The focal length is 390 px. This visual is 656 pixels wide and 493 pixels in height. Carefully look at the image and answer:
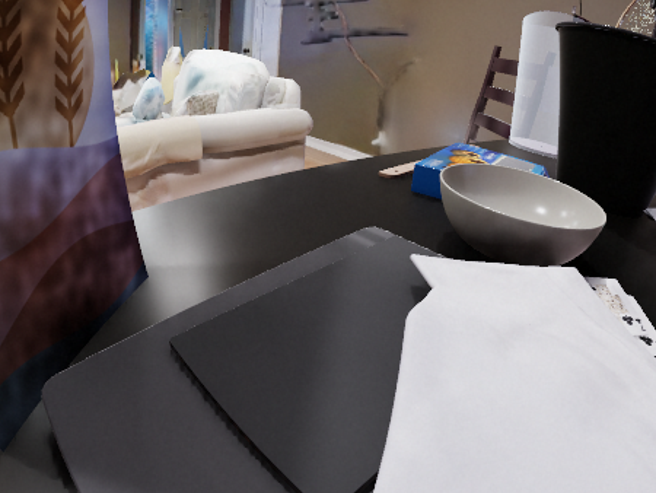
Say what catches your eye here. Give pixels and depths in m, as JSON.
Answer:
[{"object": "black bucket", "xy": [620, 164], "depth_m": 0.442}, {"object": "dark wooden chair", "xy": [484, 94], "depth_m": 1.499}, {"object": "grey bowl", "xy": [541, 209], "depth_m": 0.386}]

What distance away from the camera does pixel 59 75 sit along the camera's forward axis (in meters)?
0.179

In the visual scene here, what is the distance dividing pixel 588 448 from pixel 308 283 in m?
0.190

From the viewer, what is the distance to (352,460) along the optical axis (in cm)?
13.6

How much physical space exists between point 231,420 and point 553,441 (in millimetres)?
128

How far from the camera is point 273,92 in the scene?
1.944m

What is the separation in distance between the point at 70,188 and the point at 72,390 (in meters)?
0.118

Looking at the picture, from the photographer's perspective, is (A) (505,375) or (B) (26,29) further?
(B) (26,29)

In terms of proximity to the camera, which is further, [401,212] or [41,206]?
[401,212]

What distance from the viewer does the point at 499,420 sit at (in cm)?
8.0

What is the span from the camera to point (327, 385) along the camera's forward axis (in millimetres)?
171

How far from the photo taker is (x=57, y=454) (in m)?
0.152

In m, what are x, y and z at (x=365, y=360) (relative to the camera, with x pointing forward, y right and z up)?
(0.186, 0.018, -0.056)

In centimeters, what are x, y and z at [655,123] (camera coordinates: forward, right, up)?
(38.4, 43.8, 18.1)

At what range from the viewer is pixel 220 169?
181.9cm

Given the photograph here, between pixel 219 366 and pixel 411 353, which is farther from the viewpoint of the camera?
pixel 219 366

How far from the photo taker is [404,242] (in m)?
0.298

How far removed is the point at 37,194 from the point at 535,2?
245.9cm
